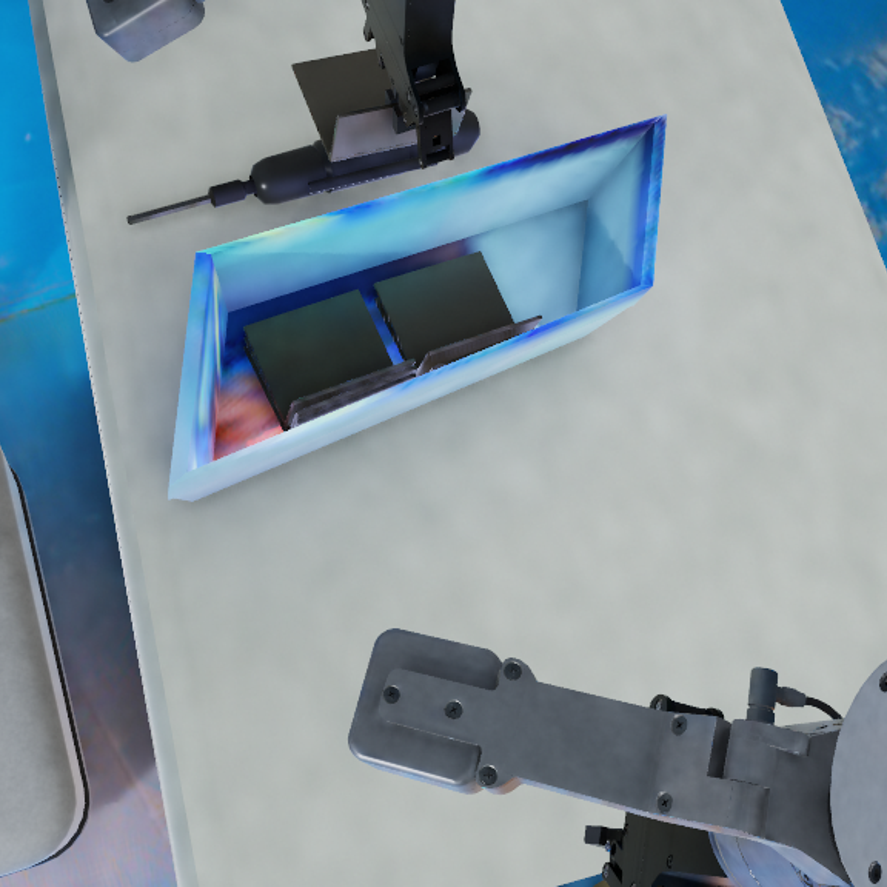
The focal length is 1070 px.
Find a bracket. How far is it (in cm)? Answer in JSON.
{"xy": [362, 390], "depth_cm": 63.3}
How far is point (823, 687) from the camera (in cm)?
68.0
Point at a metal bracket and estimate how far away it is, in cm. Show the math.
Pixel: (310, 344)
Edge pixels: (265, 377), (374, 323)
Size in pixels = √((374 - 265)² + (377 - 323)²) = 122 px
Actual size ≈ 7.9 cm
Distance from the camera = focal length · actual size / size in pixels = 1070 · 7.9 / 122 = 69.3 cm
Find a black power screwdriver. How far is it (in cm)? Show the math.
Pixel: (307, 174)
Edge pixels: (266, 157), (276, 204)
Size in pixels = √((276 - 266)² + (204 - 157)²) = 48 px
Actual size ≈ 3.0 cm
Distance from the camera = focal length · actual size / size in pixels = 1070 · 3.0 / 48 = 66.9 cm
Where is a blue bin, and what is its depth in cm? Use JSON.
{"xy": [548, 239], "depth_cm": 74.1}
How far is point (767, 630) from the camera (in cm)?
68.4
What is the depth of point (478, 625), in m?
0.649
